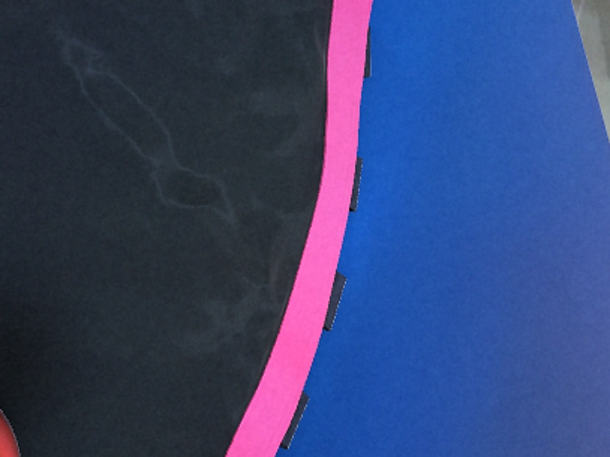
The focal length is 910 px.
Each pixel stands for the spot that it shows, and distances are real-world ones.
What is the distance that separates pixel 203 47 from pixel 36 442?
213 mm

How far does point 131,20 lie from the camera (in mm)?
418

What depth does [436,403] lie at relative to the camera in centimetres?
70.4

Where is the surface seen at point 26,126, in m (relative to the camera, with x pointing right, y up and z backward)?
(-0.115, 0.042, -0.369)

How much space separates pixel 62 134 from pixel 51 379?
105 mm

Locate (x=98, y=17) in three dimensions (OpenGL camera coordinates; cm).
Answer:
(-9.2, 9.5, -40.1)

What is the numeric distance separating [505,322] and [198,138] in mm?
449

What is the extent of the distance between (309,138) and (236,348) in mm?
135

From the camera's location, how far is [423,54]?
0.68 m

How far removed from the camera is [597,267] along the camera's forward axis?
104.3 centimetres

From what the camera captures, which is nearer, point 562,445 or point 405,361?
point 405,361

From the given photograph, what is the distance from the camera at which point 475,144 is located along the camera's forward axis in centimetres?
75.9

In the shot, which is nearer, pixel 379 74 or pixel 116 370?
pixel 116 370

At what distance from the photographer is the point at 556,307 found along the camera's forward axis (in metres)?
0.93

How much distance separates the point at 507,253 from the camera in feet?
2.69

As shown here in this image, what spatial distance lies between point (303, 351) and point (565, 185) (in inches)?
20.05

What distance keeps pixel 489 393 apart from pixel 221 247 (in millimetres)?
397

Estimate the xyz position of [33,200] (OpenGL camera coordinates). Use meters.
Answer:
(-0.112, 0.012, -0.370)

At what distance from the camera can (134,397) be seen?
0.42 m

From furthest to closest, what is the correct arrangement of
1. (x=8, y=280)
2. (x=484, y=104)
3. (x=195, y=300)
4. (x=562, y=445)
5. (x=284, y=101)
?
1. (x=562, y=445)
2. (x=484, y=104)
3. (x=284, y=101)
4. (x=195, y=300)
5. (x=8, y=280)

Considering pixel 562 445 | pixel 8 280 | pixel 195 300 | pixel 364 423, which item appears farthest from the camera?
pixel 562 445

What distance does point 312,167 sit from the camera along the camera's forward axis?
53.9cm

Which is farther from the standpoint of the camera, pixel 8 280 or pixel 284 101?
pixel 284 101
